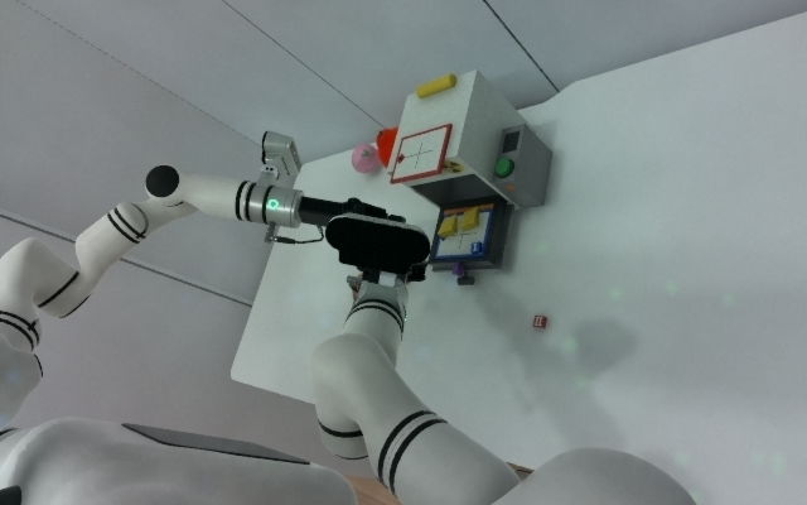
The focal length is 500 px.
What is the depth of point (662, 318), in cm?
59.4
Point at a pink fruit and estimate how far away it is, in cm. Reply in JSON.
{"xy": [363, 153], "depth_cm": 110.0}
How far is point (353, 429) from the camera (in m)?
0.369
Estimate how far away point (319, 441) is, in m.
1.523
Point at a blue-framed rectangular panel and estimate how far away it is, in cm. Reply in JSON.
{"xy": [459, 241], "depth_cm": 80.5}
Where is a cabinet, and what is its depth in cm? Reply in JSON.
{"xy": [484, 174], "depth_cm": 73.7}
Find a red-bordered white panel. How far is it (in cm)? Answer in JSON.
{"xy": [429, 153], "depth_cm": 72.8}
